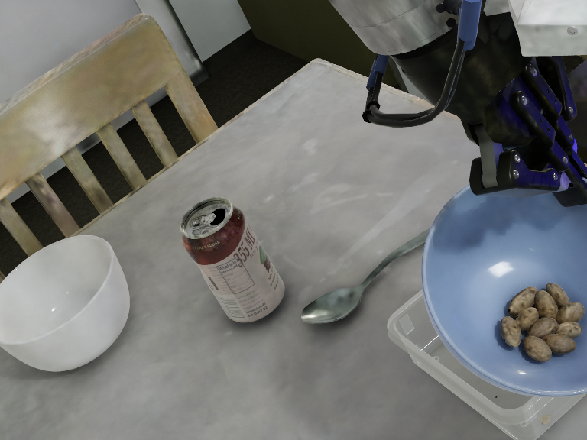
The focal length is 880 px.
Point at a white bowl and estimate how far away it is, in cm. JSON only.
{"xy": [49, 316], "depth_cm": 99.4}
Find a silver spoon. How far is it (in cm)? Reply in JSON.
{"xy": [329, 305], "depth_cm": 83.5}
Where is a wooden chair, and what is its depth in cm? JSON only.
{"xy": [43, 126], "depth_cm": 120.9}
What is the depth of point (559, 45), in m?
0.410
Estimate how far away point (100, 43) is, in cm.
122.3
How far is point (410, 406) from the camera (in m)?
0.715
